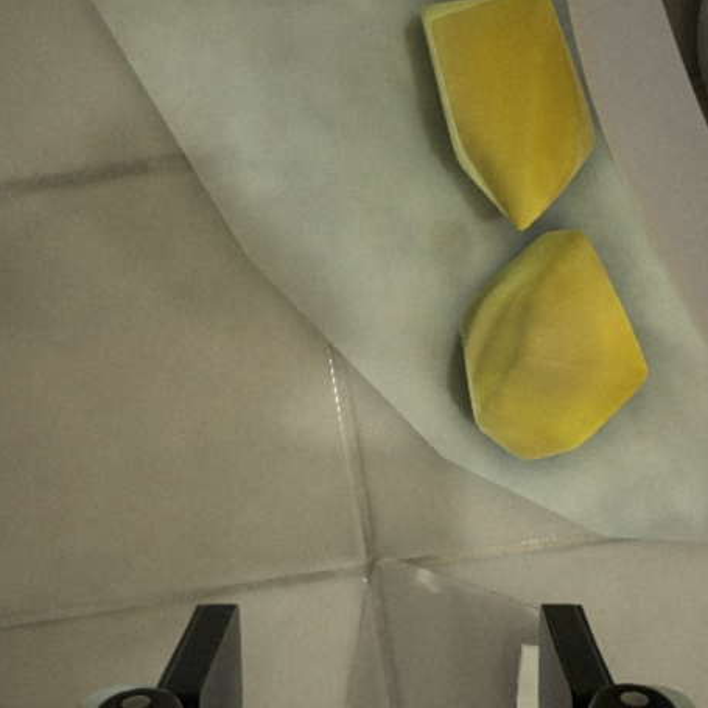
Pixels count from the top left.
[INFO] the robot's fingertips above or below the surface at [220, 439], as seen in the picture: Below.
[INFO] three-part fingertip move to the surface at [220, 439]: Left by 5 cm, up by 2 cm, forward by 9 cm.
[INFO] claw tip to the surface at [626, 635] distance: 11 cm.
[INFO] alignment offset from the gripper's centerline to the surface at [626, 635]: Right by 6 cm, down by 3 cm.
